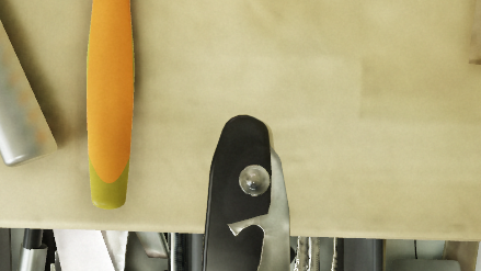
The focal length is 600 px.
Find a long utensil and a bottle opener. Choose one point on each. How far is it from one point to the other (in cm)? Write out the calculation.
Long utensil: pixel (35, 267), depth ≈ 37.7 cm
Bottle opener: pixel (235, 267), depth ≈ 15.0 cm
Offset across the image ≈ 13.1 cm
Depth offset = 37.7 − 15.0 = 22.7 cm
Straight-line distance = √(offset across the image² + depth offset²) = √(13.1² + 22.7²) = 26.2 cm
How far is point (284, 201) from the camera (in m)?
0.147
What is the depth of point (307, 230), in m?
0.226
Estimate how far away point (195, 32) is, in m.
0.220
